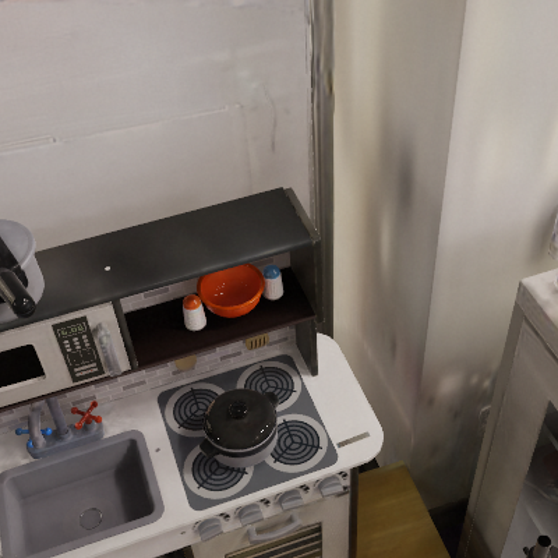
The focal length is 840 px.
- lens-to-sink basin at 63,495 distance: 1.46 m.
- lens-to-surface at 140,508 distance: 1.44 m.
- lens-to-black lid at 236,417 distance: 1.37 m.
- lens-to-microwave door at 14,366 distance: 1.22 m.
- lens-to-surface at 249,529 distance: 1.45 m.
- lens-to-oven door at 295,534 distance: 1.54 m.
